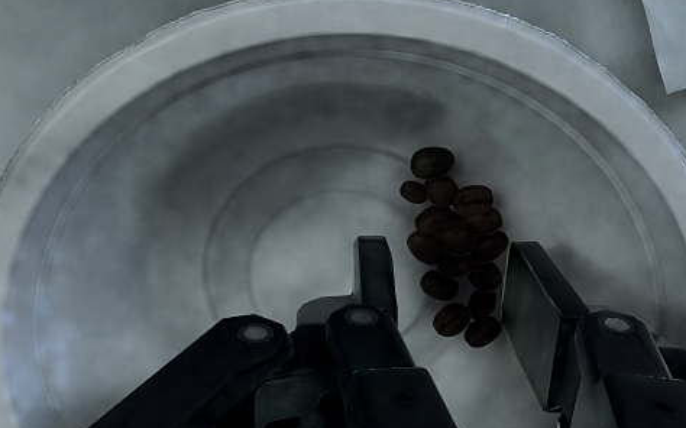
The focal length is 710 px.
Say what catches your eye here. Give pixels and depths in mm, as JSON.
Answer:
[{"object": "coffee bean", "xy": [430, 217], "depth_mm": 183}]

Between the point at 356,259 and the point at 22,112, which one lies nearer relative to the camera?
the point at 356,259

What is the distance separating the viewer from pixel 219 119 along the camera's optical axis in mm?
169

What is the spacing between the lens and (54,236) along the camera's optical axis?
0.142m

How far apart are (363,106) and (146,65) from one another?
0.217 feet

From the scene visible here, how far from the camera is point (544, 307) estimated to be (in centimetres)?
14.3

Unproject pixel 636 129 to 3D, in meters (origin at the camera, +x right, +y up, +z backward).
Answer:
(0.050, 0.014, -0.127)

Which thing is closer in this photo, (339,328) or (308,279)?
(339,328)

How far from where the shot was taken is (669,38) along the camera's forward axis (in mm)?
156

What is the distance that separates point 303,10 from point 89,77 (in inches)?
1.53

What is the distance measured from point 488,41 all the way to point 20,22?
116 millimetres

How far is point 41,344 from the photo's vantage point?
15.1cm

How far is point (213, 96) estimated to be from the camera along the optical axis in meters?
0.144

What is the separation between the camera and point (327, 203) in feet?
0.613

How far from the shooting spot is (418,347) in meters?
0.204

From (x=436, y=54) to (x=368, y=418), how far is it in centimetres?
6.6

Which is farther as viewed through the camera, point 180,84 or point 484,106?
point 484,106

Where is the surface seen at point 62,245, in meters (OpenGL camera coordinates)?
(-0.059, -0.007, -0.147)
